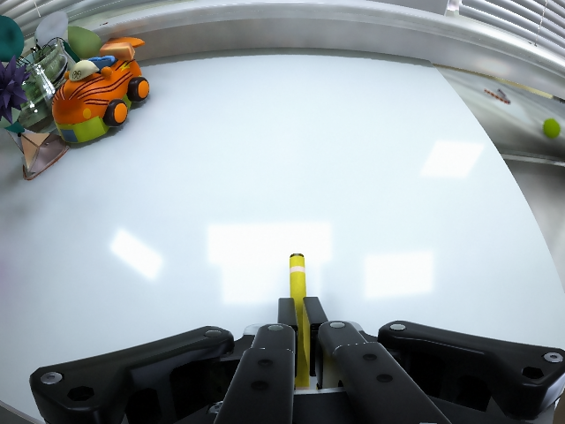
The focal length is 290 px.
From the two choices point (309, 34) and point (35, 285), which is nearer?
point (35, 285)

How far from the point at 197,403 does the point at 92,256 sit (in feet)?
0.492

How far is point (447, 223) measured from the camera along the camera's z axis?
19.0cm

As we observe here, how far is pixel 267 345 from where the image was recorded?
71 mm

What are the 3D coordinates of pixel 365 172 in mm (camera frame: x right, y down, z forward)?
(64, -31, 216)

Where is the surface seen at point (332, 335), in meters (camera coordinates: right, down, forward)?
(0.014, 0.035, 0.076)

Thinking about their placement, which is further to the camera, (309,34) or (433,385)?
(309,34)

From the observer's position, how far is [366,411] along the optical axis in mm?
37

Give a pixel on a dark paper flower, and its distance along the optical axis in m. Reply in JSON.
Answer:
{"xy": [9, 86], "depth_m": 0.131}

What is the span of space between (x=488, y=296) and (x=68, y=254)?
30.0 centimetres

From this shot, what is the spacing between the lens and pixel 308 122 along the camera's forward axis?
251 mm

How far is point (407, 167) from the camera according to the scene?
22.1 cm

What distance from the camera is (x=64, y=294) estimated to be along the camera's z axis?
154 mm

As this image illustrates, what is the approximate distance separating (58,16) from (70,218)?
10.24 inches

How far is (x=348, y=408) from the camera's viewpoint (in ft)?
0.154

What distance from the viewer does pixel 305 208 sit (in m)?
0.196

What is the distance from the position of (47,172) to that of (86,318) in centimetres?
17.1

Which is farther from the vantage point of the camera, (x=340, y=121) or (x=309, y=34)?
(x=309, y=34)

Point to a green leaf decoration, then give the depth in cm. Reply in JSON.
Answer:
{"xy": [83, 48], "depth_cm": 25.5}

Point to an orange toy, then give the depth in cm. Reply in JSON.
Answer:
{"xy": [85, 102], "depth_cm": 21.7}
